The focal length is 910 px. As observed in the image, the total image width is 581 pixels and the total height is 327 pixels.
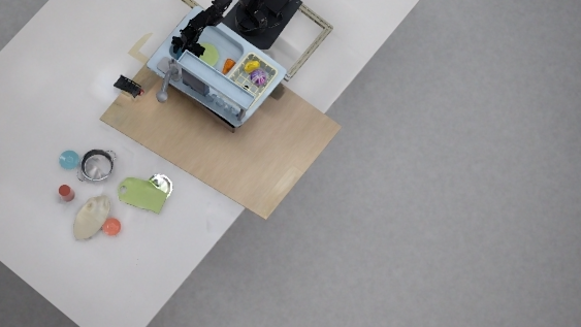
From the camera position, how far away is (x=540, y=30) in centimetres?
376.7

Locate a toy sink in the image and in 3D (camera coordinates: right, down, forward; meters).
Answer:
[201,76], at (-0.243, -0.237, 2.481)

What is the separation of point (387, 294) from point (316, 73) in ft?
3.374

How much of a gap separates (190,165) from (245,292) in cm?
83.8

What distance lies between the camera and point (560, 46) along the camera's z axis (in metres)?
3.756

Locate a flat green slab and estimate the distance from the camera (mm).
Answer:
(150,195), 2714 mm

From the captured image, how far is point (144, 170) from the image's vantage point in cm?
273.7

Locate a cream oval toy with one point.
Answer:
(88, 224)

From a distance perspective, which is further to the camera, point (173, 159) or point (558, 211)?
point (558, 211)

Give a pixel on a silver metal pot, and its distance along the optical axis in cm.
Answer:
(94, 165), 272.7 cm

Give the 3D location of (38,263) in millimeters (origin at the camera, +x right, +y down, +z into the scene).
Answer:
(-736, 293, 2647)

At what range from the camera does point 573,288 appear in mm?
3520

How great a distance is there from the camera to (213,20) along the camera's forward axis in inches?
98.60

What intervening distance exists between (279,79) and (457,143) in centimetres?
118.0

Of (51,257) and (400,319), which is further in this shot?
(400,319)

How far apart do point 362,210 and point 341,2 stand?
937 millimetres

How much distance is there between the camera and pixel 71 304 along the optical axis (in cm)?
262.7

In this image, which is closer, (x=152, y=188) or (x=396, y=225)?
(x=152, y=188)

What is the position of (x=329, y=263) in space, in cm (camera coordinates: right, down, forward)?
(15.0, 38.2, 346.7)

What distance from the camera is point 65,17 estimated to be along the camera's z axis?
9.290ft

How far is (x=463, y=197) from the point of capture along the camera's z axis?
3.571 metres
